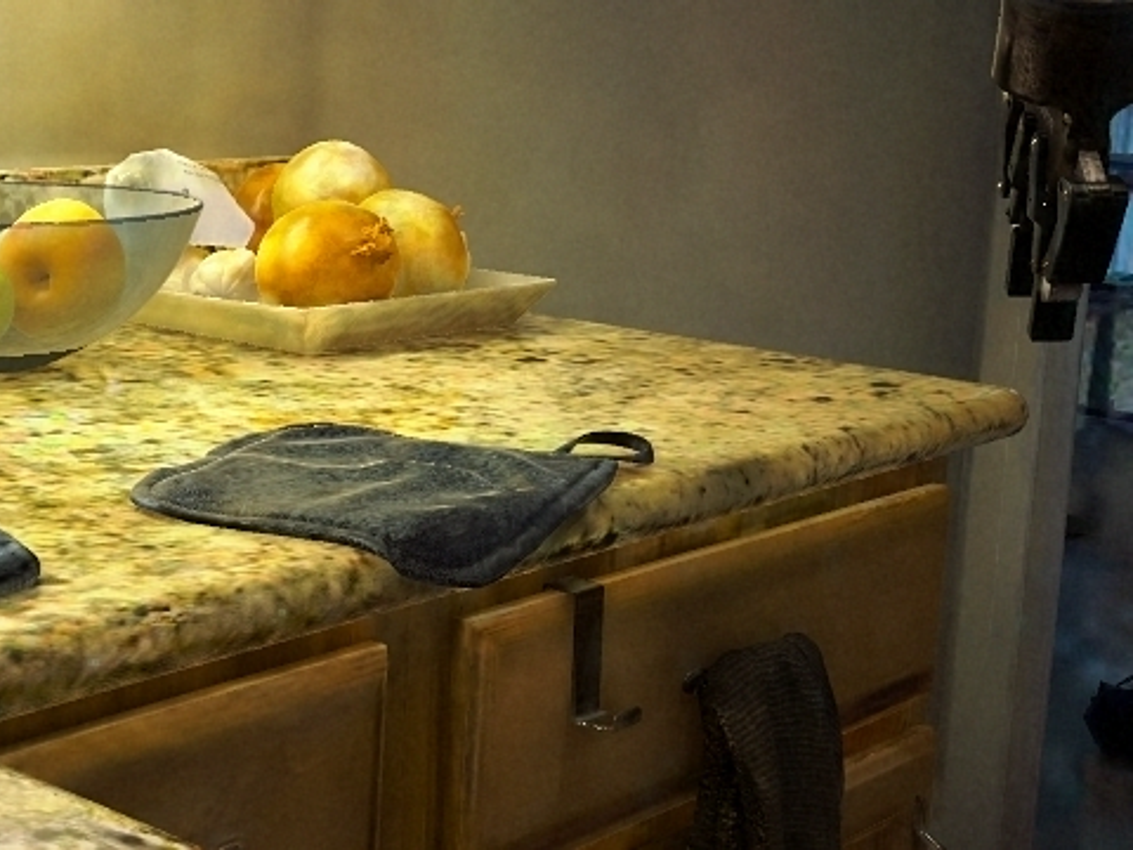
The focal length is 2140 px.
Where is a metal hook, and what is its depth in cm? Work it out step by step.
Location: (586, 681)
Opposite edges: (564, 578), (612, 734)
Apparent span = sqrt((612 - 564)**2 + (734 - 578)**2) = 163 px
Physical span ~ 8.2 cm
Depth = focal length * physical span / apparent span = 2140 * 8.2 / 163 = 107.7 cm
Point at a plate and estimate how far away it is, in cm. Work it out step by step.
Location: (409, 315)
Opposite edges: (158, 326), (537, 300)
Apparent span = sqrt((537 - 158)**2 + (326 - 300)**2) = 380 px
Physical span ~ 28.1 cm
Depth = focal length * physical span / apparent span = 2140 * 28.1 / 380 = 158.2 cm
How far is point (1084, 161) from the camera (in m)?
0.995
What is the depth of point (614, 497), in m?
1.053
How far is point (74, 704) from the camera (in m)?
0.851
